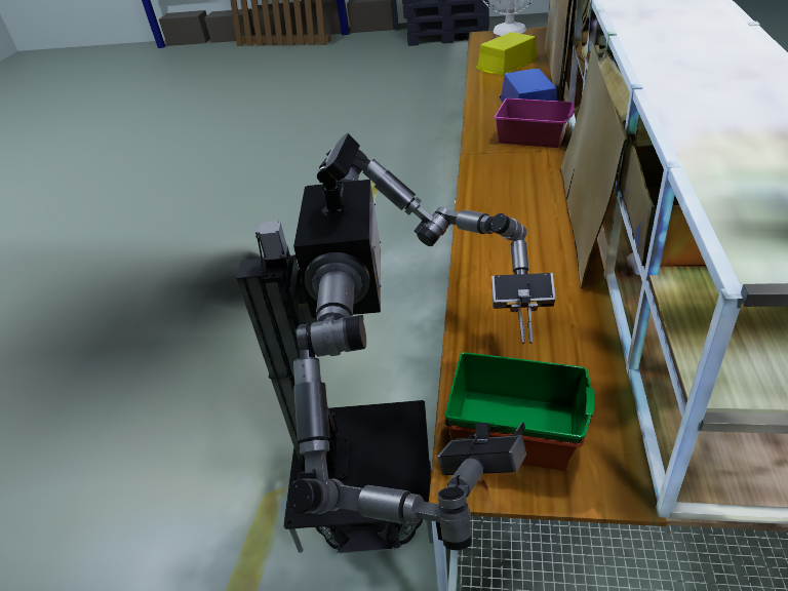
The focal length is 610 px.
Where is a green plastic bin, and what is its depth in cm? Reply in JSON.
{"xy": [549, 387], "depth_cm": 159.5}
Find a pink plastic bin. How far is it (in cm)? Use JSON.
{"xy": [554, 114], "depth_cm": 288.1}
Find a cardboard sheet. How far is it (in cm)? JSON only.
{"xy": [591, 201], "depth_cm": 201.6}
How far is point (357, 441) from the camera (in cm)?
226.4
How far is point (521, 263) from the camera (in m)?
1.64
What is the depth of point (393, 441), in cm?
224.7
